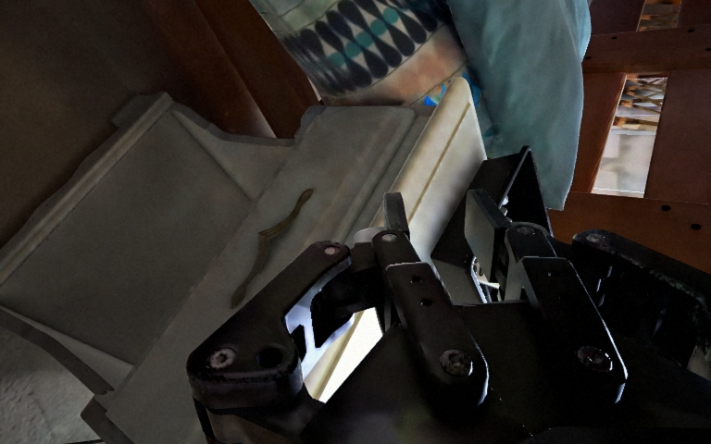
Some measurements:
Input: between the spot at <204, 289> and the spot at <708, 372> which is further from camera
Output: spot at <204, 289>
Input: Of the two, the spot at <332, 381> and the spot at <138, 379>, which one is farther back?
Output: spot at <138, 379>
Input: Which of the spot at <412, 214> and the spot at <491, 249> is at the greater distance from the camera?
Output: spot at <412, 214>
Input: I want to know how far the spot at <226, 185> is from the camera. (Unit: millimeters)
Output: 870
